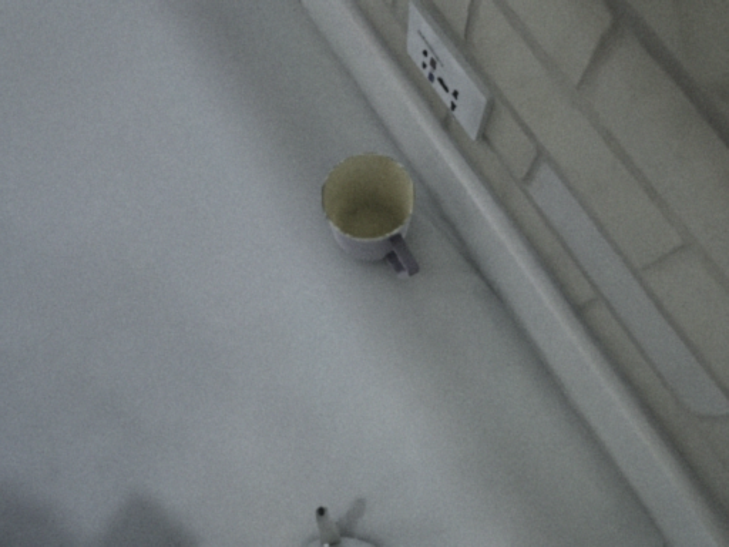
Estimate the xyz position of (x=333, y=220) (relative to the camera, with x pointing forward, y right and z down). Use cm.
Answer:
(62.7, -3.3, -5.8)

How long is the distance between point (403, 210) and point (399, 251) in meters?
0.086

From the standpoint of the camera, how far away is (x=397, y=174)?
58.5 cm

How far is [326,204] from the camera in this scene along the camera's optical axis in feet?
1.901

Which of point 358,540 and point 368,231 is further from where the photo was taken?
point 368,231

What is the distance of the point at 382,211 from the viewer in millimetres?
657

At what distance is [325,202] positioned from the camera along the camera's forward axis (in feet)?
1.869

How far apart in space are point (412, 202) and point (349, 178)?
0.080 metres

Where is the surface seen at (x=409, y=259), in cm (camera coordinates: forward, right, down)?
(55.7, 4.3, -1.3)

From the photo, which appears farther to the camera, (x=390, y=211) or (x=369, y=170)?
(x=390, y=211)

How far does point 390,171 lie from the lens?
59.0 centimetres

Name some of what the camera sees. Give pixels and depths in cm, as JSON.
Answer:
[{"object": "purple mug", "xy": [366, 193], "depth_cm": 64.7}]

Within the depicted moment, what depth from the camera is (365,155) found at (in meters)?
0.574

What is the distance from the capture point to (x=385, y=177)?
0.608 metres

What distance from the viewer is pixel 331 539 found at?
0.535m

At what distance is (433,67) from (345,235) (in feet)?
0.554

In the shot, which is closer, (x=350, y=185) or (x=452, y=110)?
(x=452, y=110)

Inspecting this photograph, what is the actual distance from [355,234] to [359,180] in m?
0.064
